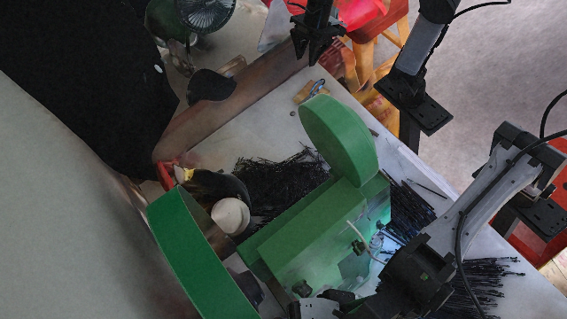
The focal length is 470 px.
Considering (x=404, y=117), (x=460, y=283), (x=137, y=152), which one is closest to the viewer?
(x=460, y=283)

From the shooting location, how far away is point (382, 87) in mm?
1231

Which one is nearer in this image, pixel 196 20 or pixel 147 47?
pixel 147 47

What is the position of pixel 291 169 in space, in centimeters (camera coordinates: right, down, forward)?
(2.1, 2.6, 117.8)

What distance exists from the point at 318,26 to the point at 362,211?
478 mm

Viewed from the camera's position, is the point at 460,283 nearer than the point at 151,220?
No

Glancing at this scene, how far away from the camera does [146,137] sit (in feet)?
3.698

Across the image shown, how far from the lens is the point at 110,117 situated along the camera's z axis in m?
1.010

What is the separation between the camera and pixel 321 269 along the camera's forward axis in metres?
0.851

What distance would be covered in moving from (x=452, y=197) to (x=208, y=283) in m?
0.679

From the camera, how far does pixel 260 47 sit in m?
1.230

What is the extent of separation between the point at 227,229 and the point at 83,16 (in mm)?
510

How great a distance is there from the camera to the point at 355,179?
0.704 metres

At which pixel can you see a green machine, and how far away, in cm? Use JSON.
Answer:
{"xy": [320, 221], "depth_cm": 73.5}

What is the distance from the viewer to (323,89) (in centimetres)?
125.6

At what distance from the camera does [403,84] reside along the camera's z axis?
42.90 inches

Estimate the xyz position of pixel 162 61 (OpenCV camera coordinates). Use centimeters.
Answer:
(-25.7, -20.8, 99.3)

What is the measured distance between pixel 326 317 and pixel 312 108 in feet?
1.001
